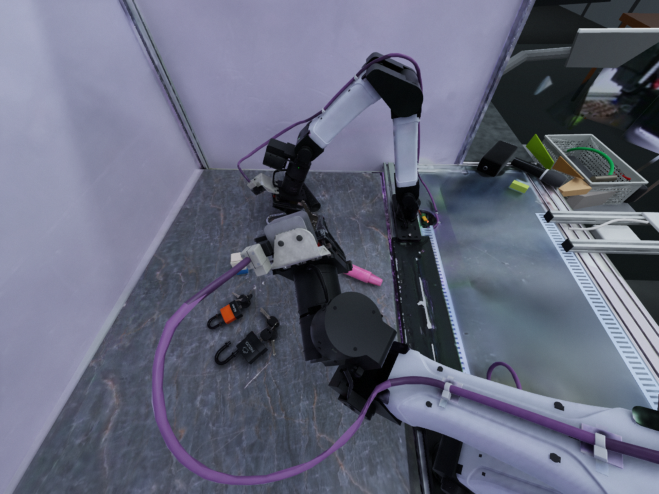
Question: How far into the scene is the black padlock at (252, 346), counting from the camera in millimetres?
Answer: ~586 millimetres

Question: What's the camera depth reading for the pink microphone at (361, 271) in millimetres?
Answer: ~694 millimetres

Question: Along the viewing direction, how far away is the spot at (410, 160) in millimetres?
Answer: ~651 millimetres

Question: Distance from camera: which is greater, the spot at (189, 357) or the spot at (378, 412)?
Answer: the spot at (189, 357)

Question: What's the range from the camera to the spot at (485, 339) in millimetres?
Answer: ~610 millimetres

